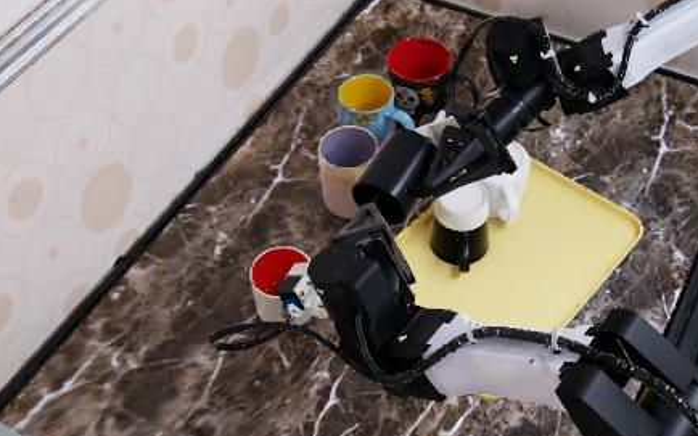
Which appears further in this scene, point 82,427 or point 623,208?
point 623,208

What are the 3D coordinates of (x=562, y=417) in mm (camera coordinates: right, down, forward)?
(267, 250, 1127)

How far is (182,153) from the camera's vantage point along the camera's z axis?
1407mm

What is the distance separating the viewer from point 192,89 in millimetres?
1369

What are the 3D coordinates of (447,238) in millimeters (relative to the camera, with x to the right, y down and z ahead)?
(137, 29, 1248)

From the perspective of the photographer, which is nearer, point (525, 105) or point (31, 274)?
point (525, 105)

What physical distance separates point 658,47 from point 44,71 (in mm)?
729

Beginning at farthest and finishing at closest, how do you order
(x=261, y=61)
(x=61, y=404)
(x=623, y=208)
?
1. (x=261, y=61)
2. (x=623, y=208)
3. (x=61, y=404)

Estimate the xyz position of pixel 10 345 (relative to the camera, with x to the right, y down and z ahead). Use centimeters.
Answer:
(-45.3, 17.0, 121.0)

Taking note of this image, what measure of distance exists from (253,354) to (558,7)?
867 mm

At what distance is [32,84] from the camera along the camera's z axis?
3.517 feet

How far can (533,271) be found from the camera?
1.267 meters

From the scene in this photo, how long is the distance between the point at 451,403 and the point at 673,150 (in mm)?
567

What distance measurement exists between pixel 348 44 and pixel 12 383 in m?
0.799

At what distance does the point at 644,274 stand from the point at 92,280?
791mm

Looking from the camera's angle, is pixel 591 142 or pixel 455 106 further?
pixel 591 142

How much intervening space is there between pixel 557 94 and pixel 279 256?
1.399 ft

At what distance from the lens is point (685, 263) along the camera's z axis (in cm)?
126.4

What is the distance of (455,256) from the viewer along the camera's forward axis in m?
1.267

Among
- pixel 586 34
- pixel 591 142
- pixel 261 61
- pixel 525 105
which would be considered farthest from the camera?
pixel 586 34

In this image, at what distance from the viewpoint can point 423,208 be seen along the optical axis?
1354 mm

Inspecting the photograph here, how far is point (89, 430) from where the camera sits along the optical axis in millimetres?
1154

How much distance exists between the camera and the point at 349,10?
1693 millimetres
